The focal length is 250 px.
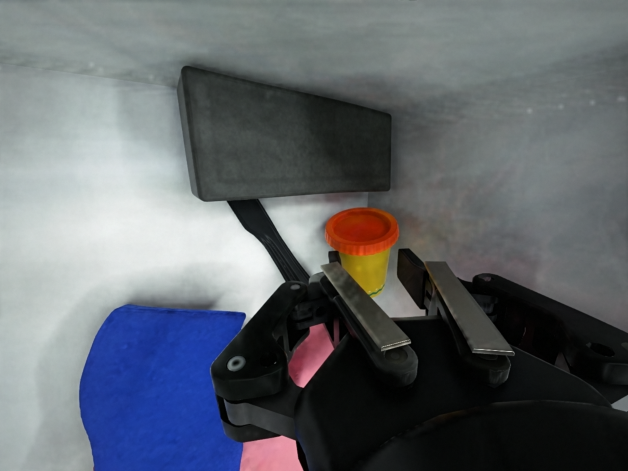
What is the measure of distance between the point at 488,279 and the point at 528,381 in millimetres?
56

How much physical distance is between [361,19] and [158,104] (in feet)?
0.317

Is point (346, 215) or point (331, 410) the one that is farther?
point (346, 215)

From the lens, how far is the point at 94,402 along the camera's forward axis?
4.26 inches

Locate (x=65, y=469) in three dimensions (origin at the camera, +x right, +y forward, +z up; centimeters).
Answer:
(-13.3, 13.3, -12.6)

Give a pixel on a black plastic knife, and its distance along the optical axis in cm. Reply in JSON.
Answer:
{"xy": [252, 210], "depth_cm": 14.8}

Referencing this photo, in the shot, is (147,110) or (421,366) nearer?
(421,366)

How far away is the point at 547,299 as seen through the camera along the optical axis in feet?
0.325

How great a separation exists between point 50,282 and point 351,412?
0.137 meters

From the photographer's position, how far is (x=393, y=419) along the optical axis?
0.198ft

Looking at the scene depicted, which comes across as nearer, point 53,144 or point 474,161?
point 53,144

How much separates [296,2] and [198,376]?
153 mm

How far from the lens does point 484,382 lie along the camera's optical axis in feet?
0.221

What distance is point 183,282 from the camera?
0.461 ft

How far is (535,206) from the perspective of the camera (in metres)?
0.118

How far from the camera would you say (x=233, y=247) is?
0.151 metres

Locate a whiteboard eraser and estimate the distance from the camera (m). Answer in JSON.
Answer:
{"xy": [256, 123], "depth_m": 0.109}

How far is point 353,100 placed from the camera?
0.147 m

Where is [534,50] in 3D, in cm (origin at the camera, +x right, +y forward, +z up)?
(7.7, 8.6, 6.4)
